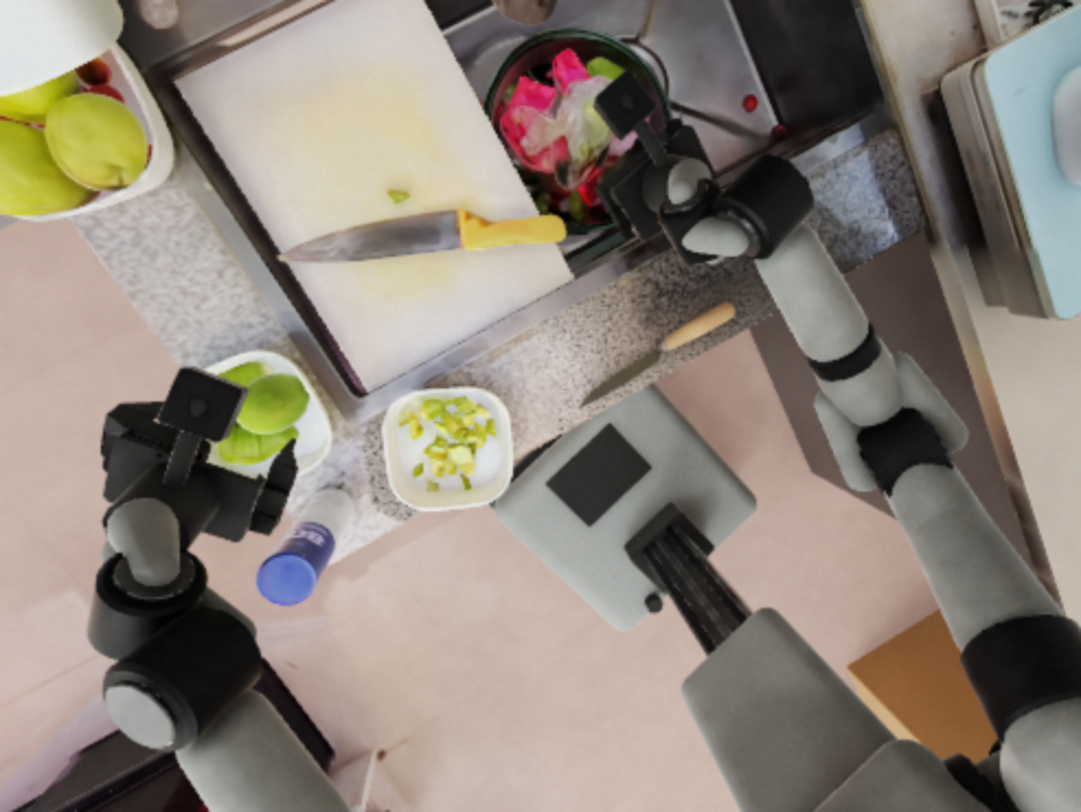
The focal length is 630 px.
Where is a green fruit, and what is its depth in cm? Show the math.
Position in the image: (270, 393)
Edges: (265, 434), (285, 373)
Apparent size = √((285 − 265)² + (434 − 373)²) = 64 px
Real size ≈ 6.4 cm
Distance from the camera = focal length × real size ÷ apparent size = 630 × 6.4 ÷ 64 = 63.0 cm
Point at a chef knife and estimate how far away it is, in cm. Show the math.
Position in the image: (384, 242)
Edges: (294, 246), (561, 220)
Apparent size = √((561 − 294)² + (246 − 220)²) = 268 px
Real size ≈ 28.6 cm
Distance from the camera = focal length × real size ÷ apparent size = 630 × 28.6 ÷ 268 = 67.2 cm
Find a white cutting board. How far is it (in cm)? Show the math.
Position in the image: (345, 69)
Edges: (250, 206), (471, 86)
Apparent size = √((471 − 250)² + (206 − 86)²) = 251 px
Real size ≈ 26.7 cm
Distance from the camera = focal length × real size ÷ apparent size = 630 × 26.7 ÷ 251 = 67.0 cm
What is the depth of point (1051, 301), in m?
0.698
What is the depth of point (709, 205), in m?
0.515
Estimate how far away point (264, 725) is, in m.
0.387
